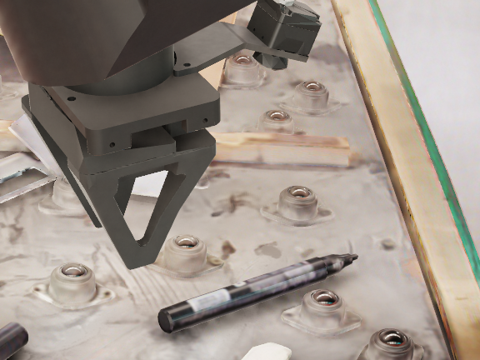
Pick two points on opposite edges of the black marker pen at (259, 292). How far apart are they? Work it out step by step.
Actual size ≈ 1.4 cm
Edges: (254, 277), (262, 301)
Size in pixels = √((262 - 254)² + (301 - 277)²) = 25 px
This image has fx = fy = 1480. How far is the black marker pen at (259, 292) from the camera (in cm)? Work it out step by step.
Distance from the camera = focal length × actual size / size in pixels = 1480 × 1.4 / 25 = 82.9 cm
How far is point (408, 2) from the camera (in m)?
2.411
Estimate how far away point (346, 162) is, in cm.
100.7
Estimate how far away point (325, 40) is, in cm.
119.4
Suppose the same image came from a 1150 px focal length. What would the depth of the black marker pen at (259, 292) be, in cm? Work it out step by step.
Distance from the camera = focal length × actual size / size in pixels = 1150 × 1.4 / 25 = 64.4 cm
